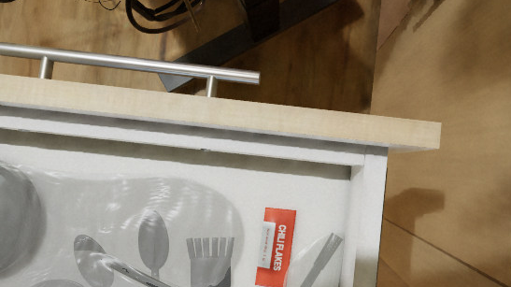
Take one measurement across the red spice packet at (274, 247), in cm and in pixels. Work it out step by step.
Physical span ≈ 2.8 cm
Endpoints: (259, 246), (291, 250)
Apparent span = √((291 − 259)² + (250 − 246)²) = 32 px
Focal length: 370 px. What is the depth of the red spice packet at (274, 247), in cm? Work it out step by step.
Depth = focal length × physical span / apparent span = 370 × 2.8 / 32 = 32.4 cm
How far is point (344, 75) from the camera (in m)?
1.073
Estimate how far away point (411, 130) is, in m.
0.251
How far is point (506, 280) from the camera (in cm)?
32.2
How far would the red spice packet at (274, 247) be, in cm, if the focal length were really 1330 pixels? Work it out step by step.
Depth = focal length × physical span / apparent span = 1330 × 2.8 / 32 = 116.4 cm
